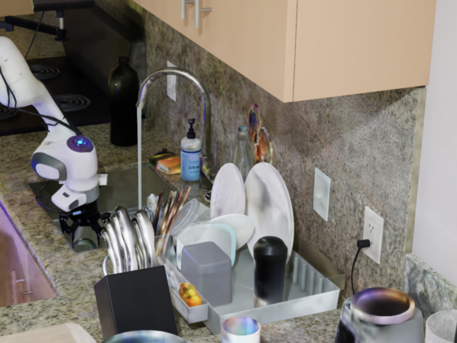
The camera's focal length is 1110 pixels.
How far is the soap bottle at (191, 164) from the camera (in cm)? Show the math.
Real span ≈ 12.9 cm
Edges: (191, 139), (191, 181)
Span in pixels = 181 - 139 = 42 px
Distance from the camera = focal length × real span / span in pixels = 1110 × 12.9 / 42 = 340.9 cm
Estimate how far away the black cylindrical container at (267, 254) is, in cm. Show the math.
Real span ≈ 6.8 cm
Edges: (254, 271), (285, 271)
Span in pixels = 285 - 254 = 31 px
Distance from the camera = focal length × real span / span in pixels = 1110 × 6.8 / 31 = 243.5 cm
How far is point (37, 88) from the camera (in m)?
2.908
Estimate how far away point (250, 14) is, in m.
2.173
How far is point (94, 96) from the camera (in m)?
3.934
